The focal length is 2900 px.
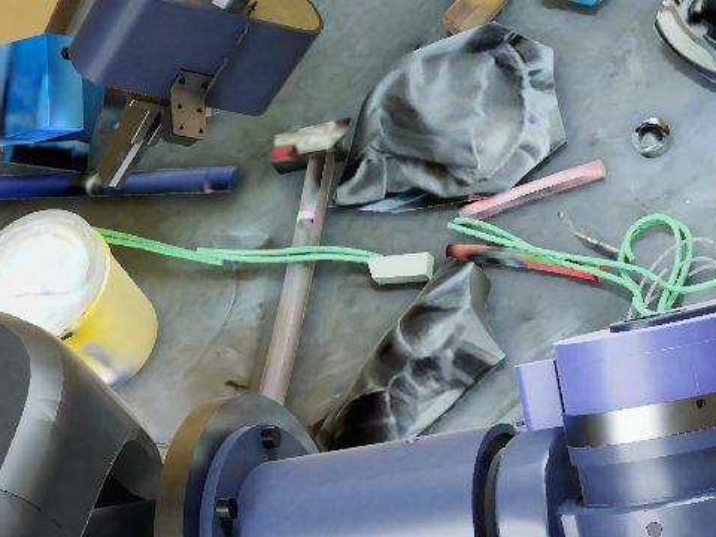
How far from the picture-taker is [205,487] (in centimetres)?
132.1

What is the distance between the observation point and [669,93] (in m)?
2.087

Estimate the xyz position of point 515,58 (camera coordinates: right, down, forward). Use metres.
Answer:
(0.115, -0.154, 2.125)

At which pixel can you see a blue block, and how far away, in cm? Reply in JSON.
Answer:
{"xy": [36, 121], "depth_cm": 225.7}

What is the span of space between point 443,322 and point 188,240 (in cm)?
27.2

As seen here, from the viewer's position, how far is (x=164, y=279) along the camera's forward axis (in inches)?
86.61

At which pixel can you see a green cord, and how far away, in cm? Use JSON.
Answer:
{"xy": [381, 264], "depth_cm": 209.1}

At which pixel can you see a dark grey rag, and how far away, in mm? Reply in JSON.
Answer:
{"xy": [442, 315], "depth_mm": 2027}

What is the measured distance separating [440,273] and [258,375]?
159 mm

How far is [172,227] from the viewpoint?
7.299ft

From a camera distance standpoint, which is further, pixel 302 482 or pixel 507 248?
pixel 507 248

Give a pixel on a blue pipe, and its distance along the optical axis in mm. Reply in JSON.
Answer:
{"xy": [173, 179], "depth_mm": 2233}

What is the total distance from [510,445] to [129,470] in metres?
0.316

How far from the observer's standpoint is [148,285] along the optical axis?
220.4 centimetres

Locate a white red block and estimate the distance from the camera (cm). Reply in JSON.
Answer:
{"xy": [318, 154], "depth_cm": 217.2}

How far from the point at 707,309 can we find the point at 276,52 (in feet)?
2.554

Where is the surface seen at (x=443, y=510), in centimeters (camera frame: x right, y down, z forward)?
(3.8, 10.7, 127.6)

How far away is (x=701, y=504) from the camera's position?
122.5cm

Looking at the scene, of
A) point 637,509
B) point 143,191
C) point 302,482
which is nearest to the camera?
point 637,509

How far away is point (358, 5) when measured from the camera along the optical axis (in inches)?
89.08

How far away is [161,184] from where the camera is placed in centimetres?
223.7

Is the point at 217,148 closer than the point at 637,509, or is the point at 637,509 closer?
the point at 637,509
